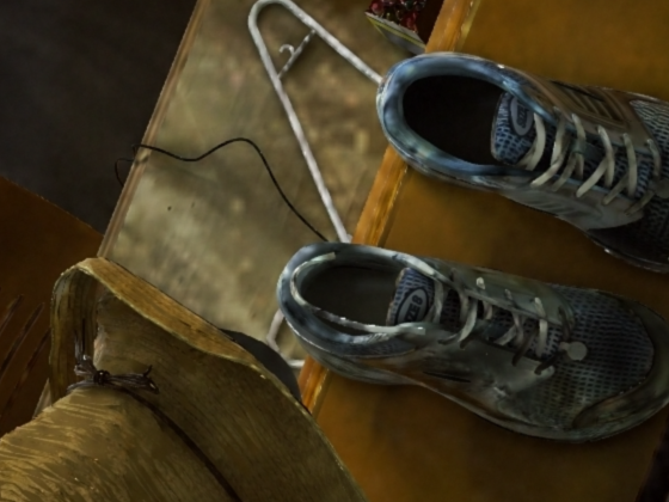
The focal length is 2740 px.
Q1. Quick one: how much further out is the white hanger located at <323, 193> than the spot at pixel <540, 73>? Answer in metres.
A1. Around 0.45 meters deeper.

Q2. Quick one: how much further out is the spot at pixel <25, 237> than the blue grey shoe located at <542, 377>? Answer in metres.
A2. Around 0.70 meters deeper.

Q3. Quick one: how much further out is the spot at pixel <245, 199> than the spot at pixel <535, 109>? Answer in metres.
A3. Around 0.58 meters deeper.

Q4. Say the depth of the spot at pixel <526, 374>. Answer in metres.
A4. 1.71 meters, roughly.

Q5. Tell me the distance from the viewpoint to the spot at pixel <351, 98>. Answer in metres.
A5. Somewhere near 2.27 meters.

